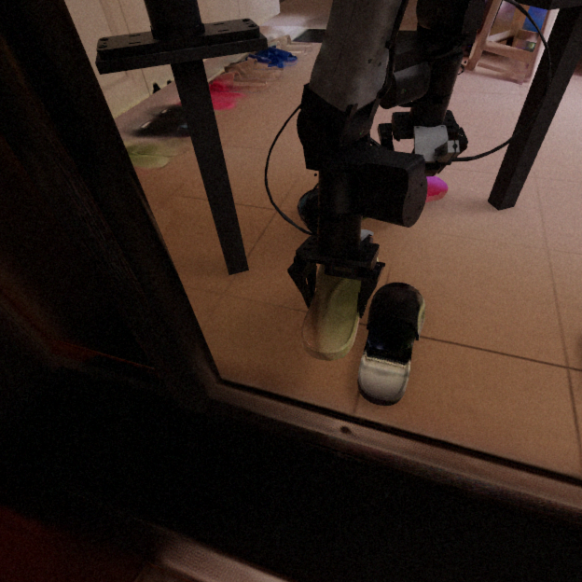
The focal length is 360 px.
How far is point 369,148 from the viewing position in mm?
416

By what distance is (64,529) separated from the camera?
0.909 feet

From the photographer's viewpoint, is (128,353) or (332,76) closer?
(332,76)

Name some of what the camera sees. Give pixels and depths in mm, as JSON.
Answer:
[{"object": "black slipper", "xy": [404, 304], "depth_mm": 593}]

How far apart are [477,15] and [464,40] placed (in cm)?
2.7

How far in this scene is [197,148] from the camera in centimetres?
57.1

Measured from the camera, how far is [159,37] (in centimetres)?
47.0

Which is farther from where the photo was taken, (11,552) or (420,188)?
(420,188)

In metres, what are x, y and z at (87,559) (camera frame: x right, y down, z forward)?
(-0.178, 0.235, 0.310)

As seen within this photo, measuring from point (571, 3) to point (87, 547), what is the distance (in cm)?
91.3

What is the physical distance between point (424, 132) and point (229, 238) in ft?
1.24

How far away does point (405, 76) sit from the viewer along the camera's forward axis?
514 millimetres

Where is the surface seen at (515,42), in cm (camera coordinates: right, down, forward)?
(95.5, -104.9, 158.0)

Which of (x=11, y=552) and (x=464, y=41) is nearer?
(x=11, y=552)

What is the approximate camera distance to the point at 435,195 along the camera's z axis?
2.756ft

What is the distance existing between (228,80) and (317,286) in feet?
4.20

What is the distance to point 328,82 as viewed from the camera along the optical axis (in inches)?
13.74

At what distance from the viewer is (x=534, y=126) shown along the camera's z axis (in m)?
0.71
